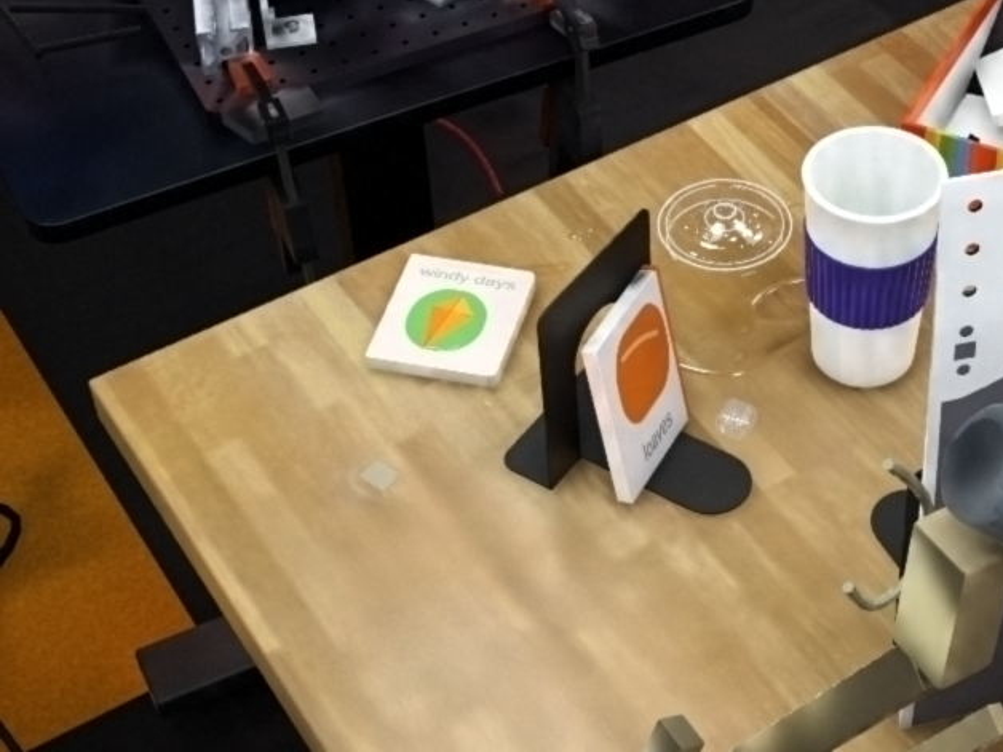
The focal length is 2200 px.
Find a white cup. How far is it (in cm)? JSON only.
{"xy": [864, 256], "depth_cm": 134.8}
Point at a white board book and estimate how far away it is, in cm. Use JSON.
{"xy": [443, 331], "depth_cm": 147.8}
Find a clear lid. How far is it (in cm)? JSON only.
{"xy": [735, 246], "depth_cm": 152.3}
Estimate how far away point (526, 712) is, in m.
1.269
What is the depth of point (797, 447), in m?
1.409
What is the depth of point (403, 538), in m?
1.365
